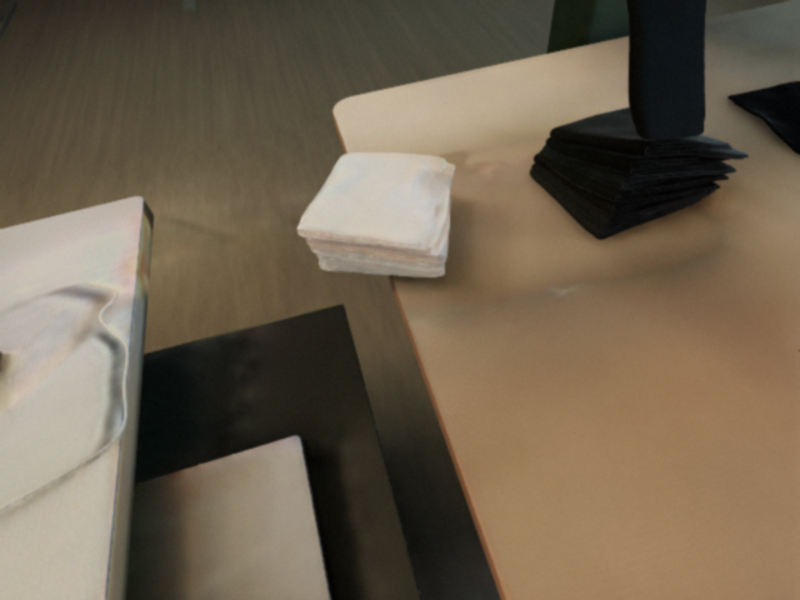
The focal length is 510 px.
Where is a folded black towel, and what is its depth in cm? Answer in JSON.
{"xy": [679, 104], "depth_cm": 52.2}
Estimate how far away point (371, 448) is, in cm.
65.3
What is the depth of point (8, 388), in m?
0.56
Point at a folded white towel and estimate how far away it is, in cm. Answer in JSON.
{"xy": [399, 218], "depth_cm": 54.4}
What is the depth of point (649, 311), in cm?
57.8
